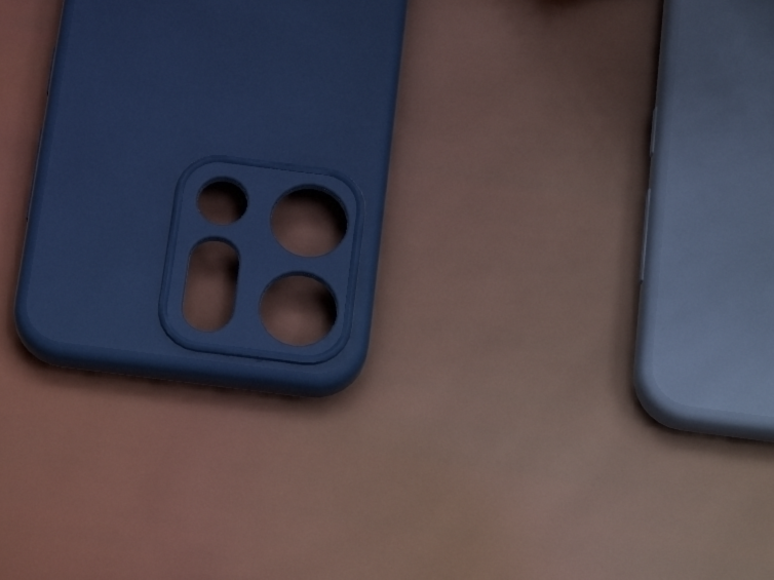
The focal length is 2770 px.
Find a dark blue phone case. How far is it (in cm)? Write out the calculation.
Location: (246, 72)
Endpoints: (43, 124), (390, 163)
Span in pixels = sqrt((390 - 43)^2 + (163 - 124)^2) = 349 px
Real span ≈ 7.3 cm
Depth = focal length * real span / span in pixels = 2770 * 7.3 / 349 = 57.9 cm
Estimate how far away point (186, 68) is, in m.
0.59
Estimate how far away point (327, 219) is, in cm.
58.7
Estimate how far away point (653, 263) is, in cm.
57.5
